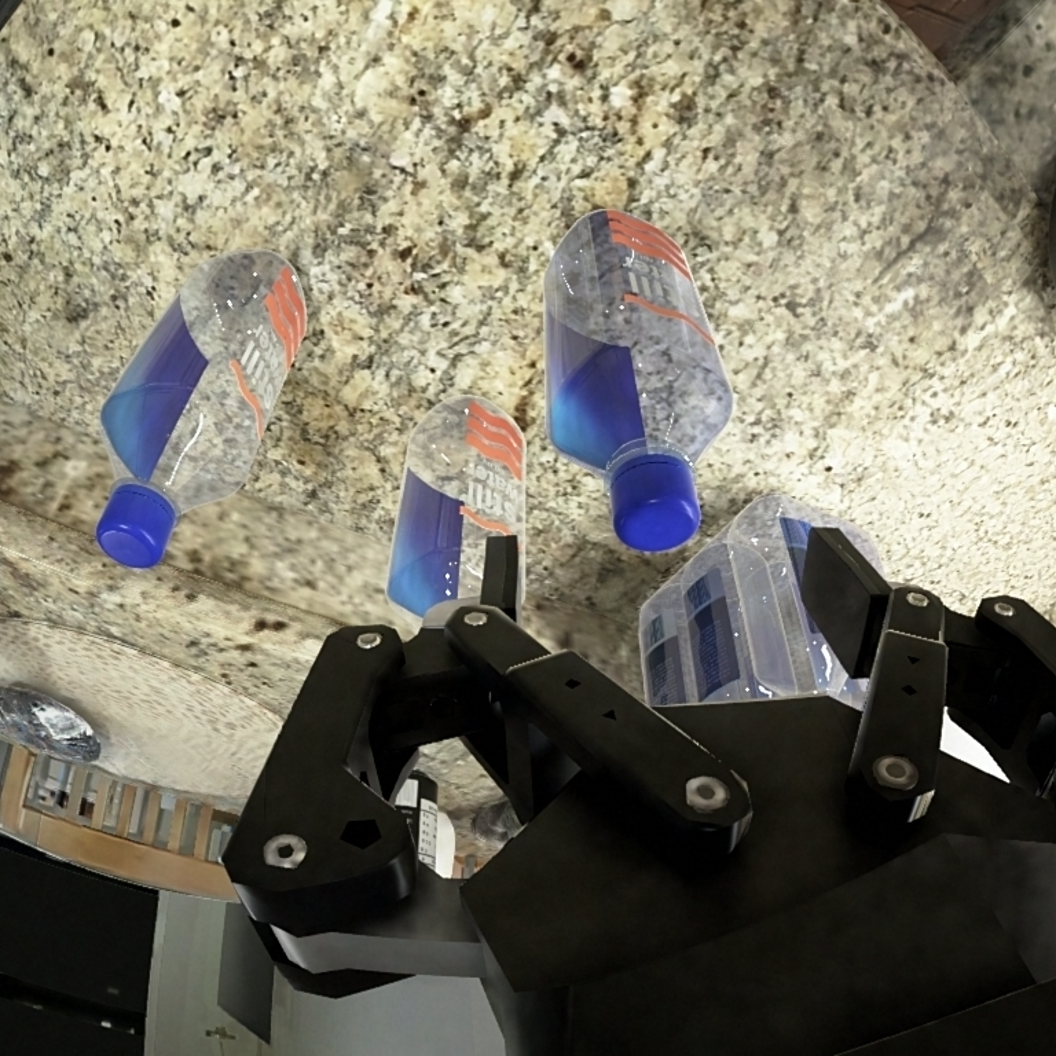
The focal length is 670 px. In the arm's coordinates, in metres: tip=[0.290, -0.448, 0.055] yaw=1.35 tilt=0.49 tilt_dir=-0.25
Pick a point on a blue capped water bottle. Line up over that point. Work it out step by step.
Blue capped water bottle: pixel (237, 354)
Spot straight below the gripper: (630, 372)
Offset right in the image ≈ -0.159 m
Offset up in the image ≈ -0.016 m (as if seen from straight overhead; perspective puts the point's pixel above the landing spot)
Image right, in the arm's axes = (cos(yaw), sin(yaw)) = (cos(1.35), sin(1.35)) = (0.219, 0.976)
Image up, in the arm's axes = (-sin(yaw), cos(yaw)) = (-0.976, 0.219)
Move = offset right * image right + offset up * image up = -0.159 * (0.219, 0.976) + (-0.016) * (-0.976, 0.219) = (-0.019, -0.159) m
Goal = tip + move = (0.290, -0.448) + (-0.019, -0.159) = (0.271, -0.607) m
Length of the move = sqrt((-0.019)^2 + (-0.159)^2) = 0.160 m
Lined up before the move (within 0.02 m)? 0.160 >= 0.02, so no
